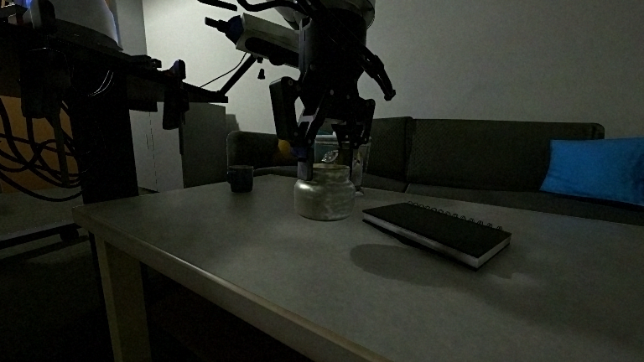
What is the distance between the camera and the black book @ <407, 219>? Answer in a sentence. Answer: I'd say 340 mm.
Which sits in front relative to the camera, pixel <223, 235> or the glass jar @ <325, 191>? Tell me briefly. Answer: The glass jar @ <325, 191>, by the look of it.
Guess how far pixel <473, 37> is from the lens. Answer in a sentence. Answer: It's about 1180 mm away.
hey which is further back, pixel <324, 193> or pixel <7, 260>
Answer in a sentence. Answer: I think pixel <7, 260>.
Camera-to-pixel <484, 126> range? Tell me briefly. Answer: Close to 1058 mm.
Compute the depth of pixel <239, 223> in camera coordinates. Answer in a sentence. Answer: It's roughly 346 mm from the lens.
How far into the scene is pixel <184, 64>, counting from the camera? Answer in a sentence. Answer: I'd say 548 mm.
